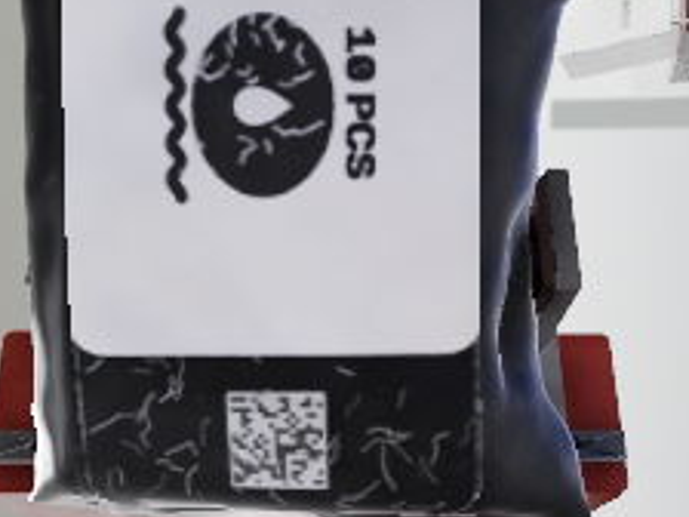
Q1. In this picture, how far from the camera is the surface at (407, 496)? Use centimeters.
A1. 12.0 cm

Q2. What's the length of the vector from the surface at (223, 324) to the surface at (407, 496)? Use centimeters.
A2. 3.4 cm

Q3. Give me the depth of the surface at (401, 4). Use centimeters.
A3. 11.5 cm

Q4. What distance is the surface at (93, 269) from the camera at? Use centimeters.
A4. 11.7 cm

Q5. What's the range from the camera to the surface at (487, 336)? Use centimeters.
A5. 12.1 cm

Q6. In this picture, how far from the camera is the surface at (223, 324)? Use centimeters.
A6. 11.8 cm

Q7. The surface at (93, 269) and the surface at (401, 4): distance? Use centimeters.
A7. 5.2 cm

